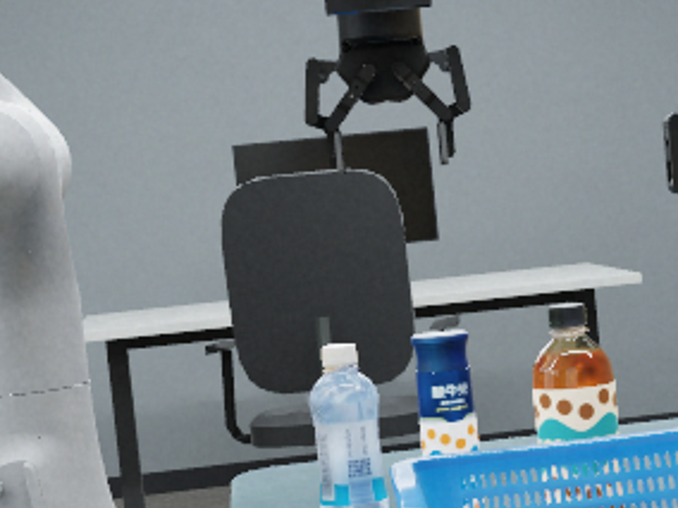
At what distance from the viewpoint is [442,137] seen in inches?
68.08

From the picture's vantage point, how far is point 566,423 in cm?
149.9

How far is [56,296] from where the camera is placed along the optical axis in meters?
1.664

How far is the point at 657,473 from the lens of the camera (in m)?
1.393

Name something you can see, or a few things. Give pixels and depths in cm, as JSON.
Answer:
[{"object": "brown tea bottle", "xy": [583, 378], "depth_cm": 149.6}, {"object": "clear water bottle", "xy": [344, 447], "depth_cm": 167.8}]

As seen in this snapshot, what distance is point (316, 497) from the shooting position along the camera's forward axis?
1.919 metres

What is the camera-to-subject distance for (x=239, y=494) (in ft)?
6.509

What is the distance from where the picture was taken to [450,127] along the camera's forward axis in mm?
1733
